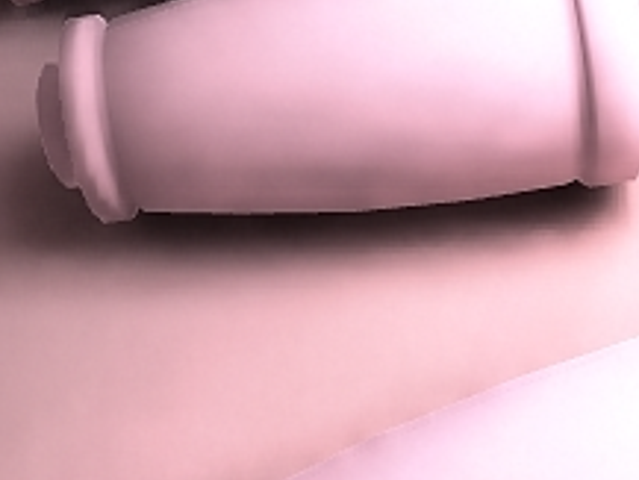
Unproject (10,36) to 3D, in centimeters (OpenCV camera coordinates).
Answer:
(-6.9, -4.5, 29.8)

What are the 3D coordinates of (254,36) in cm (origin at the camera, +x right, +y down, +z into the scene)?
(-1.1, -3.4, 22.1)

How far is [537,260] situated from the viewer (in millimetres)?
238

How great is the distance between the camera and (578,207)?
245 mm

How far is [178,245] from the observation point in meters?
0.251

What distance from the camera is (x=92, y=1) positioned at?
0.304 metres

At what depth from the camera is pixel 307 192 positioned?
229 mm

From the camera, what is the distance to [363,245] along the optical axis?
24.5cm

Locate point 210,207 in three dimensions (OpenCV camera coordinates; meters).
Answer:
(-0.019, -0.006, 0.238)

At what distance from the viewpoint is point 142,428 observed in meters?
0.224

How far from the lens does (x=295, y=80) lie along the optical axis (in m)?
0.218

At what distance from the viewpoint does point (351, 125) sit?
0.718 feet
